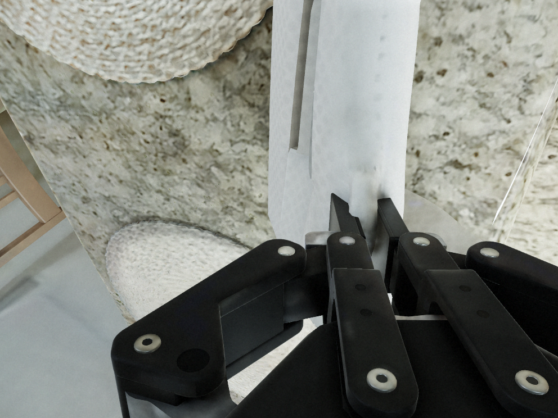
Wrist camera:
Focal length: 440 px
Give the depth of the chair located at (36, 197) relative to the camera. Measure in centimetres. 111 centimetres.
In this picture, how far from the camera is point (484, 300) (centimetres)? 10 centimetres.
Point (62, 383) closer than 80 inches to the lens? Yes.
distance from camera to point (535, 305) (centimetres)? 11 centimetres.
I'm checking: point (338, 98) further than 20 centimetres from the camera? No.
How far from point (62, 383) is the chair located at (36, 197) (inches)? 19 inches.
